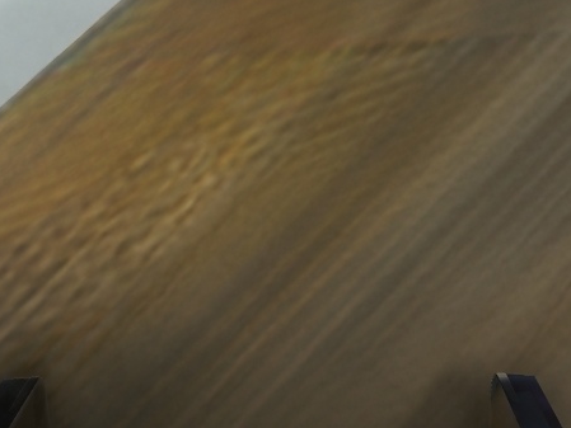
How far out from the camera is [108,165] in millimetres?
192

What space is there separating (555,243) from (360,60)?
0.202ft

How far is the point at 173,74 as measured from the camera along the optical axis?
19.8 cm

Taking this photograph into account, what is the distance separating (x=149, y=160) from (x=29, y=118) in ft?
0.10

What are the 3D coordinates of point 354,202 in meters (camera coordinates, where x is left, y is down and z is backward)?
(-0.015, -0.003, -0.187)

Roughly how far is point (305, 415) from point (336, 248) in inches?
1.45

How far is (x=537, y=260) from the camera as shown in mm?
181

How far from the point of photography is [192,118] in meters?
0.19

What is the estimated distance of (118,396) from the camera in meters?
0.18

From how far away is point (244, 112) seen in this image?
0.19 m

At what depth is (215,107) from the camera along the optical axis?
195mm

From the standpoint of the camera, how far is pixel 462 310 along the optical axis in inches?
7.02

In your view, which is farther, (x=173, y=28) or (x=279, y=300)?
(x=173, y=28)

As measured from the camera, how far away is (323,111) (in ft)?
0.64

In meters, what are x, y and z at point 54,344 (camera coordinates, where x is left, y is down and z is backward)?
(0.050, 0.028, -0.180)

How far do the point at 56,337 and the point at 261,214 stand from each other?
0.169ft

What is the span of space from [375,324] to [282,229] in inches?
1.16

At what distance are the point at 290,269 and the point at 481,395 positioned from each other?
0.159ft

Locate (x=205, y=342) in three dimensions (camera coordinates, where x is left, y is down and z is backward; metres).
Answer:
(0.017, 0.028, -0.179)
